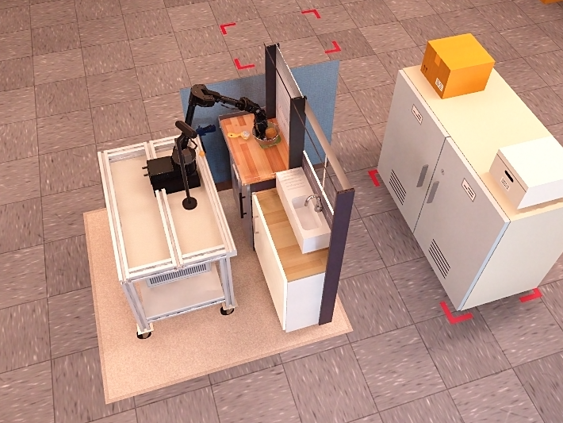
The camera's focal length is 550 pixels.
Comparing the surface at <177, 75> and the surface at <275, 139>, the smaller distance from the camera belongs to the surface at <275, 139>.
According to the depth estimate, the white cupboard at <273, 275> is 228 centimeters from the camera.
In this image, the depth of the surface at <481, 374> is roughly 230 centimeters.
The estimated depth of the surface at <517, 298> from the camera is 252 centimeters.
